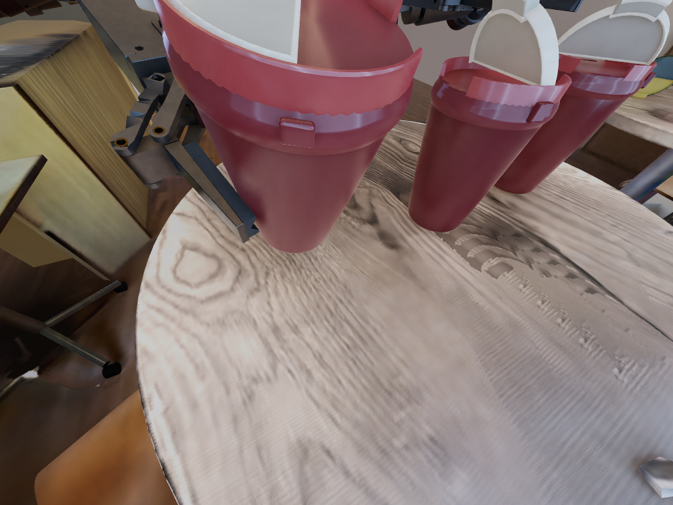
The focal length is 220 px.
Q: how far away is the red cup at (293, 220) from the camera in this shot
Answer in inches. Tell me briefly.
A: 4.7 inches.
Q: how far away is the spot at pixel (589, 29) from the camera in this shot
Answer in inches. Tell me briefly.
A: 7.9 inches.
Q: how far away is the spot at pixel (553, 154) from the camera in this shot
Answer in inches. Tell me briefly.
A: 9.7 inches.
